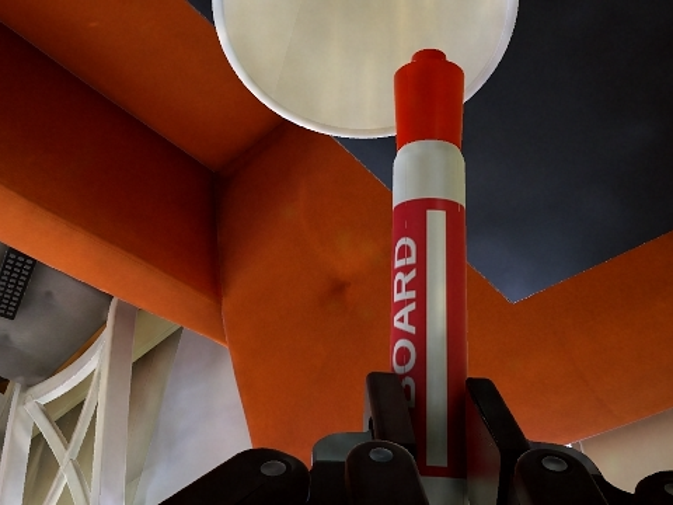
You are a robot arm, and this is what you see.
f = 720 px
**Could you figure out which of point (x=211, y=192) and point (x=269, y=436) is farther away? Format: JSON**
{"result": "point (x=211, y=192)"}

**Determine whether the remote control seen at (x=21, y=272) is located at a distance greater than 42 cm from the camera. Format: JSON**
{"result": true}

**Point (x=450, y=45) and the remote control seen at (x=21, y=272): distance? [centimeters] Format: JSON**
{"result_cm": 94.3}

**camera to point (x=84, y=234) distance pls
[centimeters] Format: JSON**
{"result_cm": 78.1}

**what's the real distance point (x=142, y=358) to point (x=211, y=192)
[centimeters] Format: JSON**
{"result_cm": 89.4}

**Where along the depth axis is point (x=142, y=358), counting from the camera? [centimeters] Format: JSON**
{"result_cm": 174.8}

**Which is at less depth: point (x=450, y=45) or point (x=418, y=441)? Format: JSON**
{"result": "point (x=418, y=441)"}

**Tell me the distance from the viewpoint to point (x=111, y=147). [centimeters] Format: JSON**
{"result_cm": 87.3}

